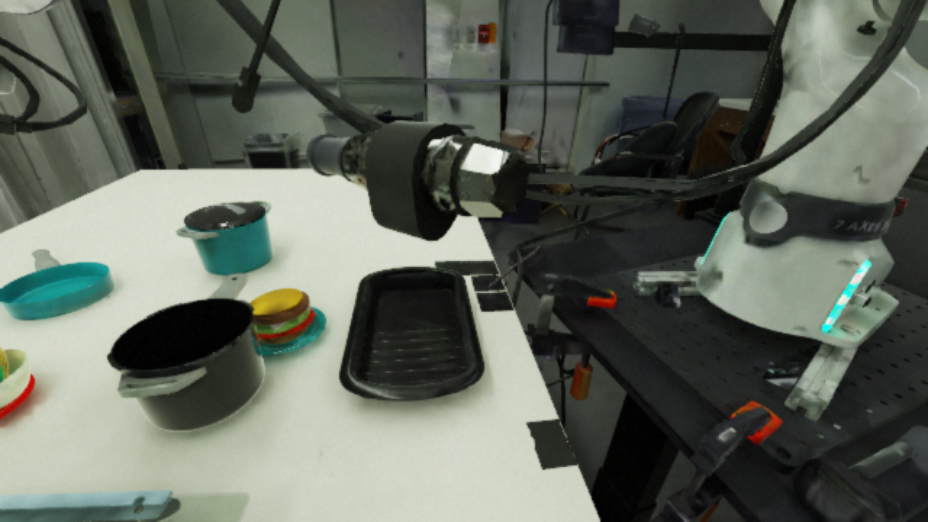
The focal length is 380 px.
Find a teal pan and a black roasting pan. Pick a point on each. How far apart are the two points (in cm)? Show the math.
Teal pan: at (61, 290), depth ≈ 55.5 cm
Black roasting pan: at (435, 326), depth ≈ 51.0 cm
Gap across the image ≈ 54.9 cm
Depth gap = 55.5 - 51.0 = 4.5 cm
Straight-line distance = sqrt(gap across the image^2 + depth gap^2) = sqrt(54.9^2 + 4.5^2) = 55.1 cm
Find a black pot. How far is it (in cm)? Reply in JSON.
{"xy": [170, 371], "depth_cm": 32.1}
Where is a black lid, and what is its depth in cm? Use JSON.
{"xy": [226, 210], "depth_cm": 61.0}
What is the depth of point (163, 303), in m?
0.540
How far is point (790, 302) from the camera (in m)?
0.392
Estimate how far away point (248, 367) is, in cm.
37.8
